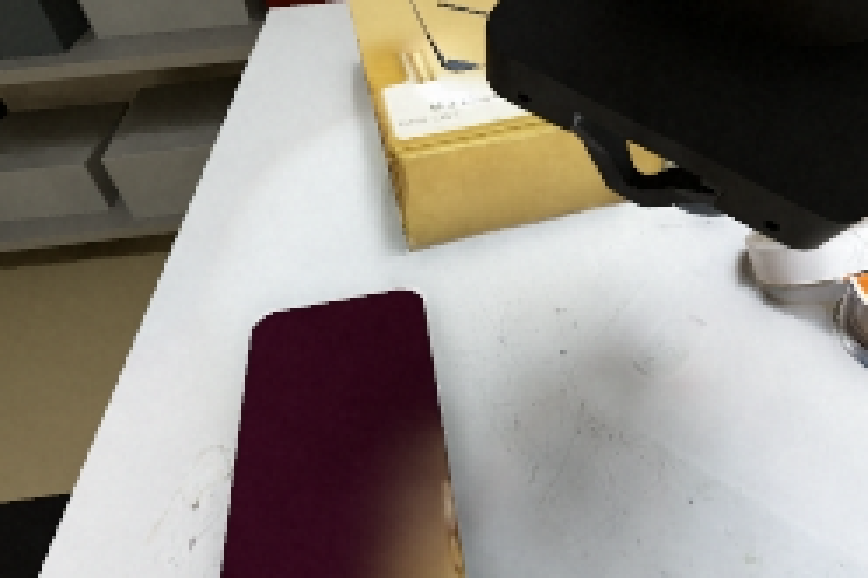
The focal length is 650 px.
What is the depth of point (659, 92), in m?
0.100
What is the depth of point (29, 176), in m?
1.308
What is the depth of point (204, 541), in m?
0.215
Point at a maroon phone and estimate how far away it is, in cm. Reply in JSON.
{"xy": [351, 436], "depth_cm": 22.7}
